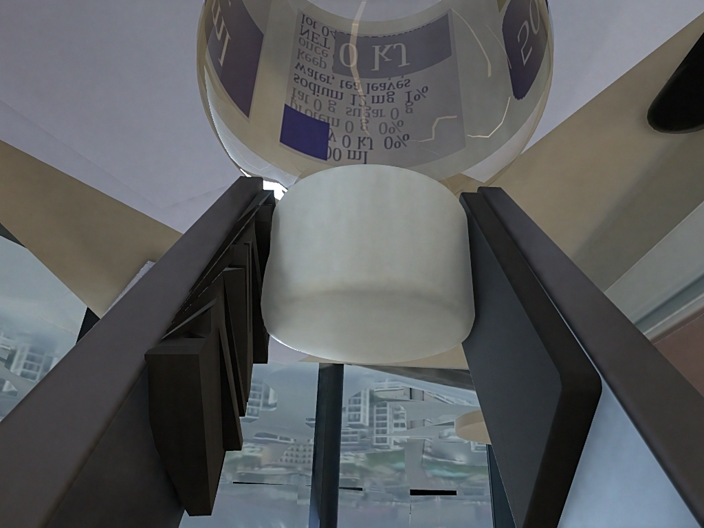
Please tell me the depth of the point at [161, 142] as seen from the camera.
roughly 38.9 cm
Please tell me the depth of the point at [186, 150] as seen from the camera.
roughly 39.5 cm
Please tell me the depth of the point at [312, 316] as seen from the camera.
roughly 6.5 cm
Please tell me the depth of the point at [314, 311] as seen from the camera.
roughly 6.3 cm
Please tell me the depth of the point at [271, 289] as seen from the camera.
roughly 6.3 cm
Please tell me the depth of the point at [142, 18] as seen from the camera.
roughly 29.4 cm
